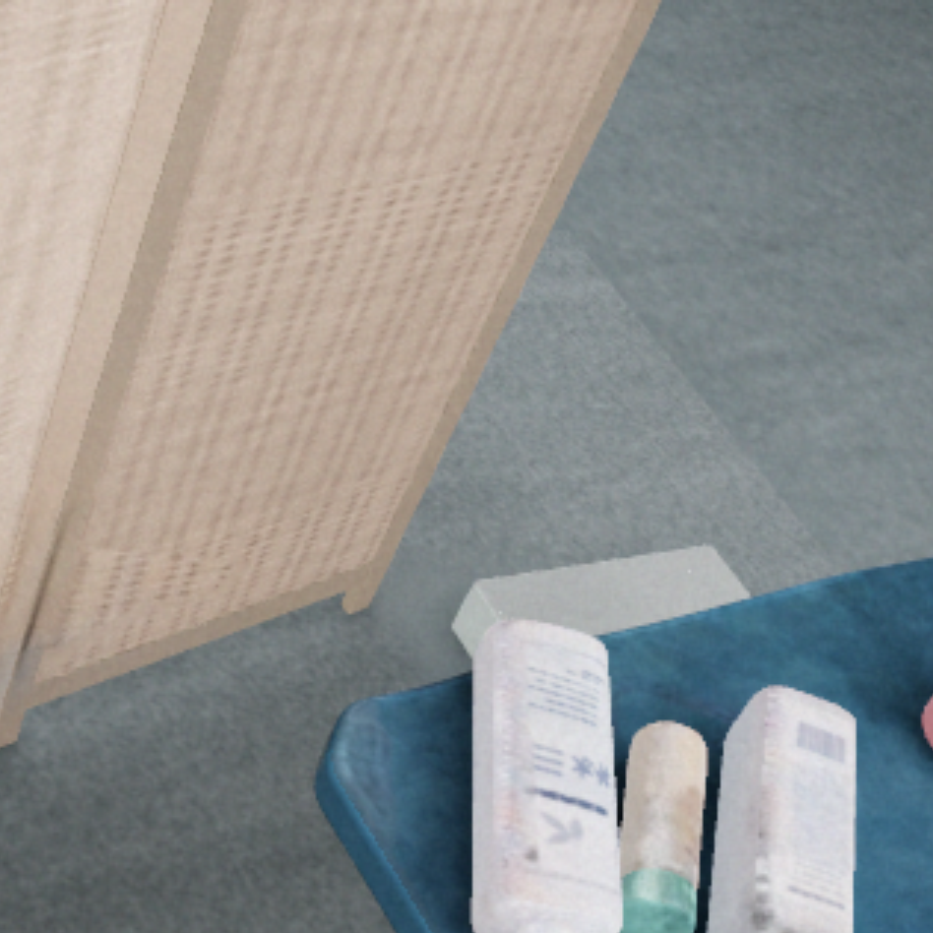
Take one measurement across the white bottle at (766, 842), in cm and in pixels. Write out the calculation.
Physical size ~ 6.8 cm
Edges: (714, 838), (853, 850)
Size in the image = sqrt((853 - 714)**2 + (850 - 838)**2) = 140 px
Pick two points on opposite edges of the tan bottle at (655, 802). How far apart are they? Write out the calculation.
Physical size ~ 3.8 cm
Edges: (623, 800), (702, 806)
Size in the image = sqrt((702 - 623)**2 + (806 - 800)**2) = 79 px
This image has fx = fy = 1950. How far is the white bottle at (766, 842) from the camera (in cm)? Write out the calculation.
Depth = focal length * physical size / size in the image = 1950 * 6.8 / 140 = 94.7 cm
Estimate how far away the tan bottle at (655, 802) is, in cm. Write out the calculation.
Depth = focal length * physical size / size in the image = 1950 * 3.8 / 79 = 93.8 cm
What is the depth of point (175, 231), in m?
1.39
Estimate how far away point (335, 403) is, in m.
1.71
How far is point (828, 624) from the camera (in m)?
1.12
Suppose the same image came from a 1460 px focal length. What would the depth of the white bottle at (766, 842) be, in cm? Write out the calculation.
Depth = focal length * physical size / size in the image = 1460 * 6.8 / 140 = 70.9 cm
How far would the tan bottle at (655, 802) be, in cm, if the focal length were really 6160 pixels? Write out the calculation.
Depth = focal length * physical size / size in the image = 6160 * 3.8 / 79 = 296.3 cm
